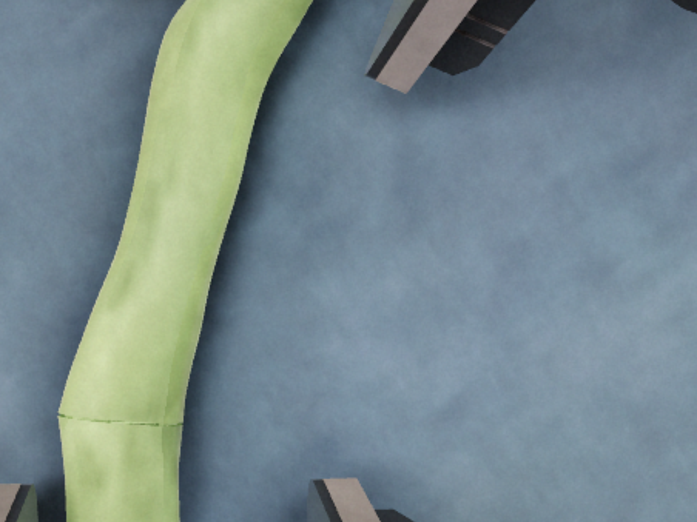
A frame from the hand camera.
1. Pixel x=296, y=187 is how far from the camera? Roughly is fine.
Approximately 17 centimeters.
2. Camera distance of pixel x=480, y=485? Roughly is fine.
17 centimeters from the camera.
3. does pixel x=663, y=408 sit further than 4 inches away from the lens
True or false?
True.
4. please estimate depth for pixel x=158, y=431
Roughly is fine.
I'd estimate 15 centimeters.
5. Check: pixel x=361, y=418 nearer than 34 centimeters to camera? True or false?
True.
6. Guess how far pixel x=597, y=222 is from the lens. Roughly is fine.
About 18 centimeters from the camera.
